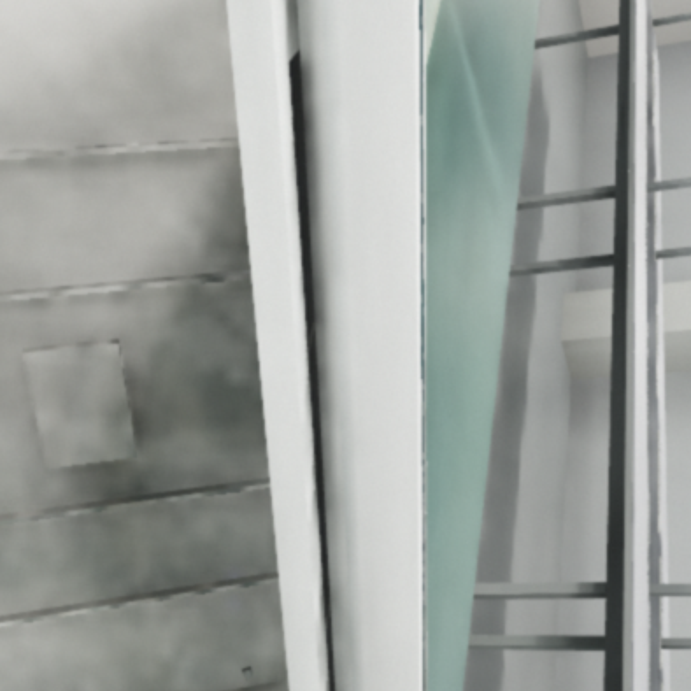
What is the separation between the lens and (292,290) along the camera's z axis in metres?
0.080

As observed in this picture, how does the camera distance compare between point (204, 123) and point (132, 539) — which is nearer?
point (204, 123)

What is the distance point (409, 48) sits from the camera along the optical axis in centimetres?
7.5

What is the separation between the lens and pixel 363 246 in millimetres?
81

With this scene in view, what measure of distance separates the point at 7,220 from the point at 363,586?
0.163 meters

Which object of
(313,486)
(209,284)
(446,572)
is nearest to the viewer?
(313,486)

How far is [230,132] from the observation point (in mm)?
228

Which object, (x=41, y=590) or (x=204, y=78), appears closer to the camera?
(x=204, y=78)

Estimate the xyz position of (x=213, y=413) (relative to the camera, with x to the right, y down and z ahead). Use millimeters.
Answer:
(-34, 18, 255)

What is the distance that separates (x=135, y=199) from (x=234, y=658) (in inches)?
5.55

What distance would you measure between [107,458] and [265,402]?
17.8 cm

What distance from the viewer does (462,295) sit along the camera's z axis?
1.056 m

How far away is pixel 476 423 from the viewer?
106.9 centimetres

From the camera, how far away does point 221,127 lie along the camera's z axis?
22.8 cm

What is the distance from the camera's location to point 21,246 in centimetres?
23.0

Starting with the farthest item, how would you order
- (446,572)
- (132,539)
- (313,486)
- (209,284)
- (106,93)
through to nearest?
(446,572)
(132,539)
(209,284)
(106,93)
(313,486)

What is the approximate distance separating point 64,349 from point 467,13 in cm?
105.3

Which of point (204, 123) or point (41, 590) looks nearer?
point (204, 123)

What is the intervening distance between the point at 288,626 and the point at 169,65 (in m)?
0.158

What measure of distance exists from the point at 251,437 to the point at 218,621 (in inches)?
2.42

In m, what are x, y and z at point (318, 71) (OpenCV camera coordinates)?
(-0.002, -0.022, 0.079)

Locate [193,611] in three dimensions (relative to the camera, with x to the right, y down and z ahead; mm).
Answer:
(-44, 77, 279)

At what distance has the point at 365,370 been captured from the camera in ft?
0.280
